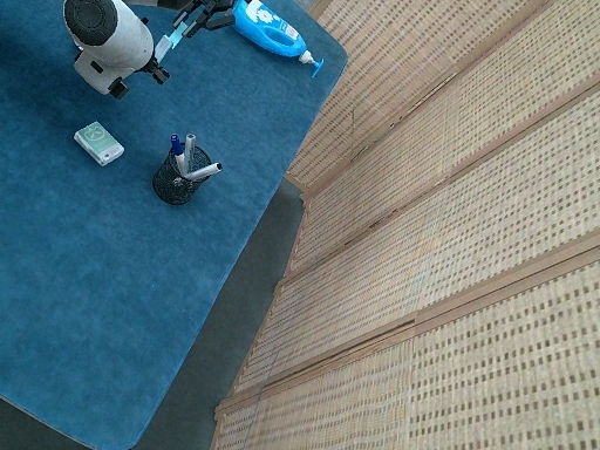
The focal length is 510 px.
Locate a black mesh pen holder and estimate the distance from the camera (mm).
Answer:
[168, 195], 990 mm

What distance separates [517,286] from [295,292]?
3.273 feet

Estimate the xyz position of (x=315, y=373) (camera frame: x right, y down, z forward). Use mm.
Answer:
(39, 361, 1243)

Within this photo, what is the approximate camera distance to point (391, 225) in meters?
1.465

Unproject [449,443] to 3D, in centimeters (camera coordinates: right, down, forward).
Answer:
(23.7, 34.7, 80.9)

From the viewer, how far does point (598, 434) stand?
2.063 feet

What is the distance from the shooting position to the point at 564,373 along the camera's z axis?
0.707 m

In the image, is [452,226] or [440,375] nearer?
[440,375]

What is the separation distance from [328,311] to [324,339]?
0.116 m

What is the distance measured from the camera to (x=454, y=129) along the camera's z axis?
1493 mm

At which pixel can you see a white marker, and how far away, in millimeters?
(212, 169), 953 millimeters

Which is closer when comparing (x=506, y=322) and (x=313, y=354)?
(x=506, y=322)

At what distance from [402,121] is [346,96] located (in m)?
0.224

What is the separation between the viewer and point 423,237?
1253mm

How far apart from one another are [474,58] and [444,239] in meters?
0.766

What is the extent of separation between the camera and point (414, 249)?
4.104 ft

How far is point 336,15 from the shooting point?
167.3 centimetres

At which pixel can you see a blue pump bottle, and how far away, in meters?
(270,36), 1.405 meters

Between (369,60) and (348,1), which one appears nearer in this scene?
(348,1)

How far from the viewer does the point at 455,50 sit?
1.632m
